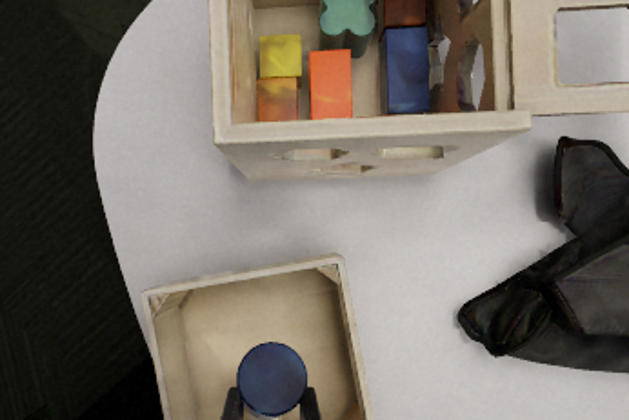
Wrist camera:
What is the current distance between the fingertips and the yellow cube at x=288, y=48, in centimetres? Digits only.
23.6
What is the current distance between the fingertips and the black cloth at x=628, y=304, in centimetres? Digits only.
24.9
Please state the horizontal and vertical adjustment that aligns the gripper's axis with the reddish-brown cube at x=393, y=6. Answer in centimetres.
right by 8.2, then up by 22.3
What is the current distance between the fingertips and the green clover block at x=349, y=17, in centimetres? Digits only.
24.6
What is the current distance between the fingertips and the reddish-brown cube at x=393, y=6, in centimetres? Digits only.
26.9
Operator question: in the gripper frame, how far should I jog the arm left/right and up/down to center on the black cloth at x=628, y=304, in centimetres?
right by 22.8, then up by 2.4
